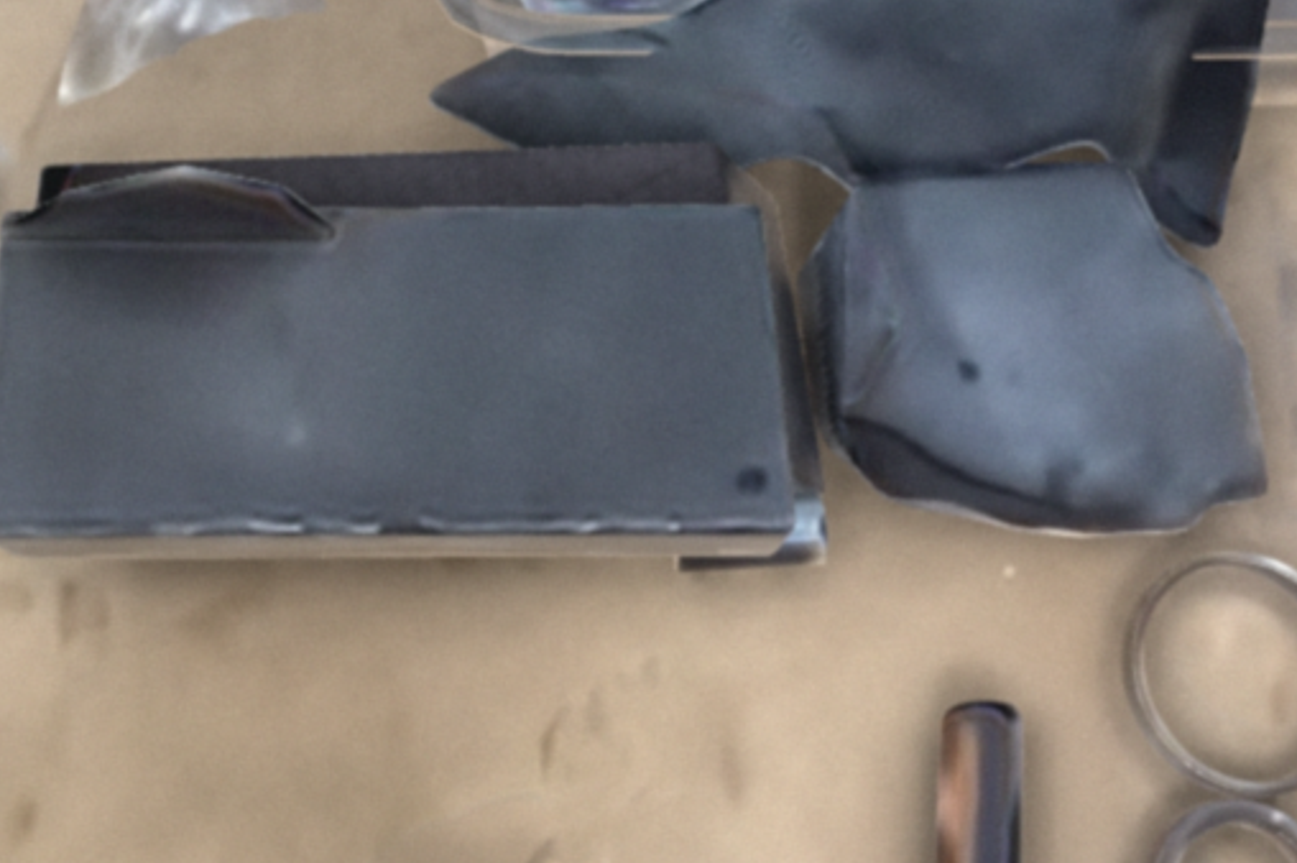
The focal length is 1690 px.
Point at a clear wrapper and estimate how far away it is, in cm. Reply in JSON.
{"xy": [195, 3], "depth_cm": 32.4}
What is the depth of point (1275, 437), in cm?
34.8
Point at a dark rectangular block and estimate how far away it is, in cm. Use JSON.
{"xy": [358, 338], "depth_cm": 27.6}
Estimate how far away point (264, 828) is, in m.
0.294
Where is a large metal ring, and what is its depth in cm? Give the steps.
Pixel: (1160, 734)
Opposite edges: (1242, 551), (1242, 795)
Size in pixels = 795 - 551 = 244 px
Real size ≈ 4.6 cm
Distance = focal length · real size / size in pixels = 1690 · 4.6 / 244 = 31.9 cm
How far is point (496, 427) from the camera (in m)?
0.272
